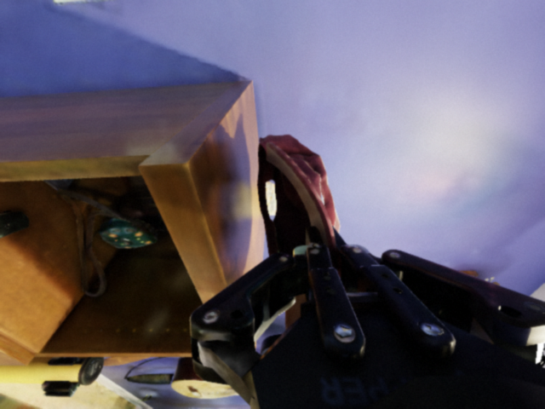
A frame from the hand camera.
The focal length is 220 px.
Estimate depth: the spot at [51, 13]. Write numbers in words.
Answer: Four hundred sixteen millimetres.
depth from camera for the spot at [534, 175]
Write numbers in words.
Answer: Five hundred eighty-four millimetres.
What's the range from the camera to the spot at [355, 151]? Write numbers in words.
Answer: Five hundred fifty-nine millimetres.
